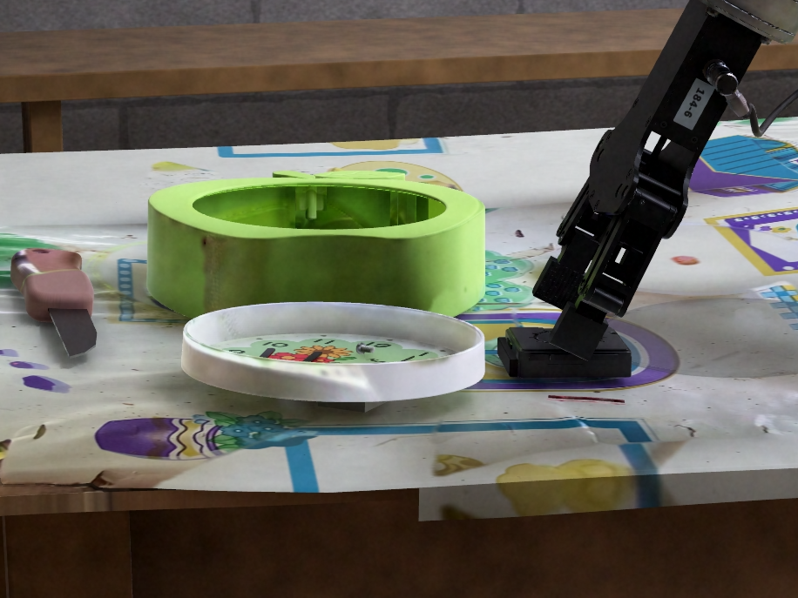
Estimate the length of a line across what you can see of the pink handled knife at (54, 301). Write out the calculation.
Physical size ≈ 3.2 cm
Edges: (27, 312), (92, 287)
Size in pixels = √((92 − 27)² + (312 − 287)²) = 70 px
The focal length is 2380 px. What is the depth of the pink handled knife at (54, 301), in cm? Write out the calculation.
Distance from the camera = focal length × physical size ÷ size in pixels = 2380 × 3.2 ÷ 70 = 108.8 cm
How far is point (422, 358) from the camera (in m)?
0.966
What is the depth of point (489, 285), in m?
1.153
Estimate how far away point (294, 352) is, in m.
0.966
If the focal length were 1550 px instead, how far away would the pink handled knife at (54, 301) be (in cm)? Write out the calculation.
Distance from the camera = focal length × physical size ÷ size in pixels = 1550 × 3.2 ÷ 70 = 70.9 cm
